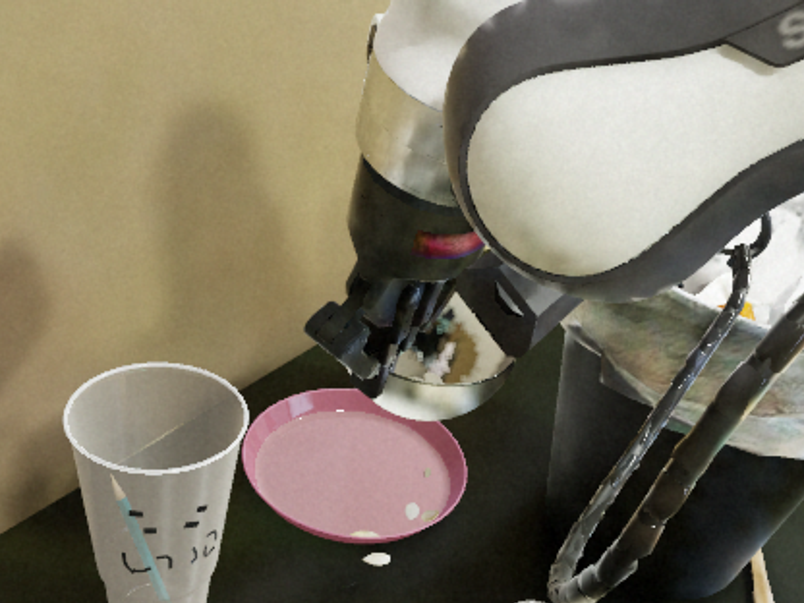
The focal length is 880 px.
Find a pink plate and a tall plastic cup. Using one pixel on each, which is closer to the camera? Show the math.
Pink plate: at (308, 439), depth ≈ 76.1 cm
Tall plastic cup: at (114, 422), depth ≈ 53.0 cm
Depths: 53.0 < 76.1
Answer: tall plastic cup
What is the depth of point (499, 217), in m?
0.270
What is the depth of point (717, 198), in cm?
24.2
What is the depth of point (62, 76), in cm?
50.3
